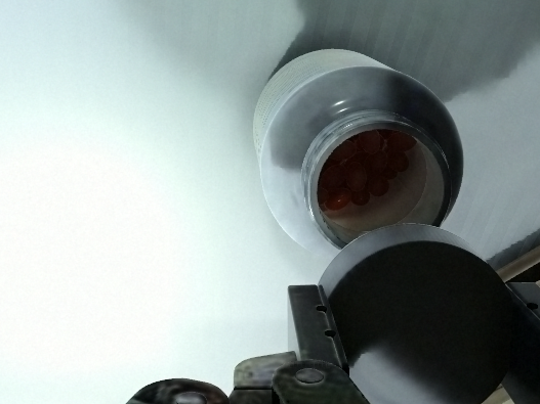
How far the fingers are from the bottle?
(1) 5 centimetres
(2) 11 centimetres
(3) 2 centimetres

2

